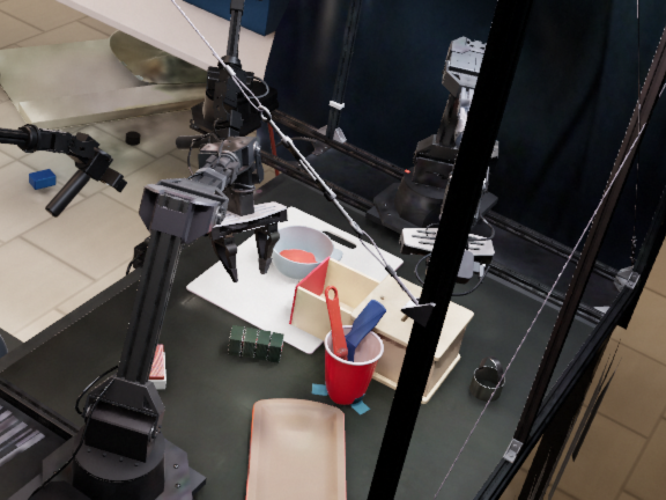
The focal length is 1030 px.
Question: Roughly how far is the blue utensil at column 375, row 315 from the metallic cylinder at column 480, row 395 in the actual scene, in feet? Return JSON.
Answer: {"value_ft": 0.8}

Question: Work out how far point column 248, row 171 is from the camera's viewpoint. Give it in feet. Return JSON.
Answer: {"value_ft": 5.5}

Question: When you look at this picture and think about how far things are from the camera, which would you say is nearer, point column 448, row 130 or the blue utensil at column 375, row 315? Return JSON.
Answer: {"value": "blue utensil at column 375, row 315"}

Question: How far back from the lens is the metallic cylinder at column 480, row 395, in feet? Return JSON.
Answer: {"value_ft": 5.8}

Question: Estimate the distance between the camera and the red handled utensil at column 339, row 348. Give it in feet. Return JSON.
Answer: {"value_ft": 5.5}

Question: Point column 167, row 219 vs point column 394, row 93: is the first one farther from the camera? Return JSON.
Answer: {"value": false}

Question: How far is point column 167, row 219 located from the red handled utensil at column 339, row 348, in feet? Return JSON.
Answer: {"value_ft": 1.5}

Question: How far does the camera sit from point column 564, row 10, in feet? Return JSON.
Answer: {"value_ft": 6.5}

